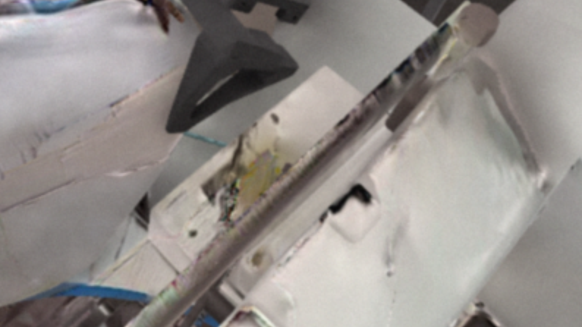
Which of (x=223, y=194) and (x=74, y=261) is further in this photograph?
(x=223, y=194)

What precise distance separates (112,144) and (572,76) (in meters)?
0.25

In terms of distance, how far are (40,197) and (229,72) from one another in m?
0.13

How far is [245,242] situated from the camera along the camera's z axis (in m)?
0.18

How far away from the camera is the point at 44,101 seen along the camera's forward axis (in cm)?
23.8

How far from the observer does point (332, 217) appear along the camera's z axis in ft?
0.69

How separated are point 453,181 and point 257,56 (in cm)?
10.8

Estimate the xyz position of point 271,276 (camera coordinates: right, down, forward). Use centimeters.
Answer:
(-0.7, 4.1, 19.9)

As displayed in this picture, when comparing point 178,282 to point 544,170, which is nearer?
point 178,282

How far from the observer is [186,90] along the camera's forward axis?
279mm

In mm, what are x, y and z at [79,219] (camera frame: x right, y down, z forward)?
(-134, 35, 337)

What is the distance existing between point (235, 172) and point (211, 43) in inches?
8.03

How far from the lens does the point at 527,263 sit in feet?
1.17

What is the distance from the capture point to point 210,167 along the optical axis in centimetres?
44.3

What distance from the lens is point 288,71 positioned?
0.972 feet

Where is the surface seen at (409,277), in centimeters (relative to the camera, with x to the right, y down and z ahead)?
(4.6, 4.4, 21.3)

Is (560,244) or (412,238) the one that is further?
(560,244)

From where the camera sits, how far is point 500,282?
40.4 centimetres

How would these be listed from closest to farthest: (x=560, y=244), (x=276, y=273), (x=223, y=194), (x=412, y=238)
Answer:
(x=276, y=273) < (x=412, y=238) < (x=560, y=244) < (x=223, y=194)

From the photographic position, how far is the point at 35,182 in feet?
0.91

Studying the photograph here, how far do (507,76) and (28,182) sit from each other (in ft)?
0.82

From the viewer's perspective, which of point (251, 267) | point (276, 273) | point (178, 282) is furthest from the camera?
point (251, 267)
